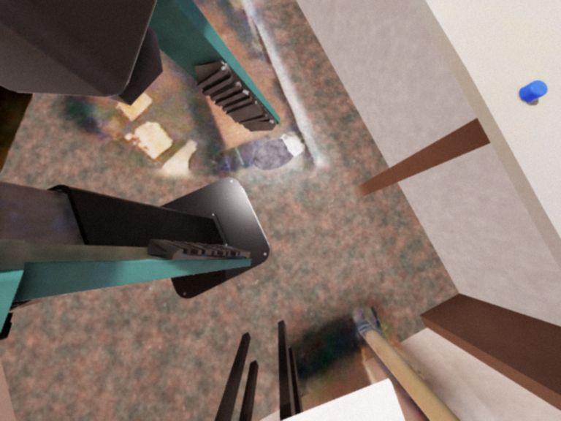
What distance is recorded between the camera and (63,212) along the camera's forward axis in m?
0.24

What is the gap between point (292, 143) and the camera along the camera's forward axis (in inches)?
50.39

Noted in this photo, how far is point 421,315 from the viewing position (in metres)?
1.16

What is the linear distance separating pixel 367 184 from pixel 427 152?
43.4 centimetres

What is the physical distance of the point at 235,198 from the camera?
0.86 meters

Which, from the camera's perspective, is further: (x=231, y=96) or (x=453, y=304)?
(x=453, y=304)

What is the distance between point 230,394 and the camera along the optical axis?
691 mm

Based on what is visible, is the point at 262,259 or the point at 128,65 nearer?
the point at 128,65

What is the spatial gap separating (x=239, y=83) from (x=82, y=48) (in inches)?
3.04

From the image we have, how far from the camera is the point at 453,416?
0.56 meters

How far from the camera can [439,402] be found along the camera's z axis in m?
0.60

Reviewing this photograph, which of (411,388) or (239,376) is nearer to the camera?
(411,388)

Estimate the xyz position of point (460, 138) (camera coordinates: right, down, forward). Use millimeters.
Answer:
(567, -227, 544)

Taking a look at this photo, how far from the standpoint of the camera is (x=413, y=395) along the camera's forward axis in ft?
2.18

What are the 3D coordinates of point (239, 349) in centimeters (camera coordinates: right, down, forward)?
(-22.8, 78.1, 97.0)

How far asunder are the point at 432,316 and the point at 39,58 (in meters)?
1.64

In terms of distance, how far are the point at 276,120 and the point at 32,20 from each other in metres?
0.10
